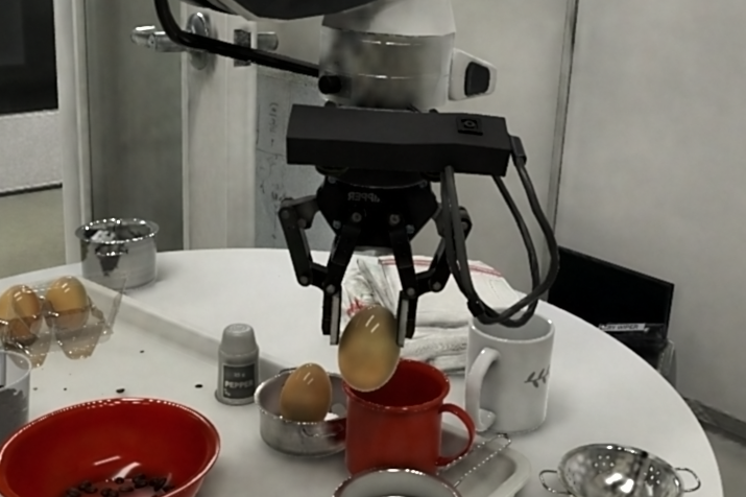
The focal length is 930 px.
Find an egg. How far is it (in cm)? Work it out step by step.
Pixel: (367, 362)
Edges: (368, 305), (368, 391)
Span in pixels = 391 - 305 = 86 px
Actual span ~ 6.1 cm
Distance from the camera = focal length * actual span / span in pixels = 930 * 6.1 / 86 = 66.0 cm
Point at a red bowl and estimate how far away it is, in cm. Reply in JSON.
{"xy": [172, 451], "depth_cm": 76.7}
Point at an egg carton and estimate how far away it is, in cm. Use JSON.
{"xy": [96, 299], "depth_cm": 85.3}
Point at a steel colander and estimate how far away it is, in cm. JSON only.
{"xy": [619, 492], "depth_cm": 78.0}
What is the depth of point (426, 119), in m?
0.555
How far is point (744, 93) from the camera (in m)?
1.181
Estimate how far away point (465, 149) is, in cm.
54.1
